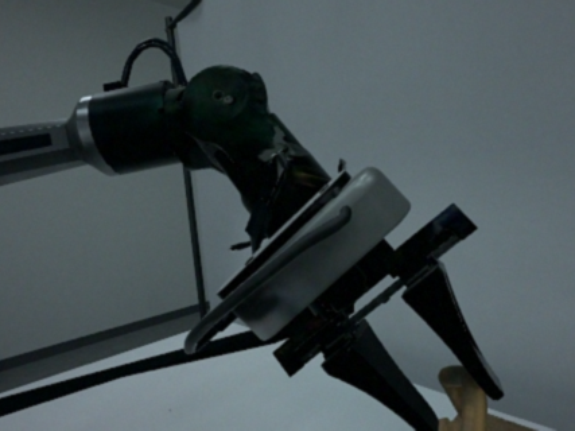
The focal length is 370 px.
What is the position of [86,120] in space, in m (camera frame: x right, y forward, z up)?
(-0.126, 0.240, 0.060)

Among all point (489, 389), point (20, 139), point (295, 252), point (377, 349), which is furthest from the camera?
point (20, 139)

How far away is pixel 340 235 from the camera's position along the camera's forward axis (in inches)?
5.71

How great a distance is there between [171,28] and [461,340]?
1.573 metres

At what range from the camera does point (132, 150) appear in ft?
0.805

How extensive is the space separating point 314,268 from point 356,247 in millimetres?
19

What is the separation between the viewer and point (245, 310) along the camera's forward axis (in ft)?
0.512

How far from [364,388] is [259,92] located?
7.37 inches

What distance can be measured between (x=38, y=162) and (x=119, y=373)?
0.533ft

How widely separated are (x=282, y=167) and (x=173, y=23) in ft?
4.845

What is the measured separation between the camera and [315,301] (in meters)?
0.206

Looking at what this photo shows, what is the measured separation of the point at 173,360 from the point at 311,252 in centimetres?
18.6

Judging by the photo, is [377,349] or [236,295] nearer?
[236,295]

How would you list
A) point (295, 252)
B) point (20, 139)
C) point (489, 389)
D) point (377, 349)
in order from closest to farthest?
point (295, 252) → point (489, 389) → point (377, 349) → point (20, 139)

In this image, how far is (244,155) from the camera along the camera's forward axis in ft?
0.731

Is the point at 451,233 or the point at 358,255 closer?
the point at 358,255

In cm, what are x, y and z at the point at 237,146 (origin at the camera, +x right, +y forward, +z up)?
(-3.0, 22.5, 4.2)

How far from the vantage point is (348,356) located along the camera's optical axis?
0.201 metres

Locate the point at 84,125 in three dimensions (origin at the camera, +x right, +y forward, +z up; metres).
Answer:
(-0.128, 0.240, 0.056)

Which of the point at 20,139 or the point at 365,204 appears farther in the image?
the point at 20,139

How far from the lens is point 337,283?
19.2cm

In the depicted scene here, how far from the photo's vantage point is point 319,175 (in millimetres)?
224

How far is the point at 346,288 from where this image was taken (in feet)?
0.615
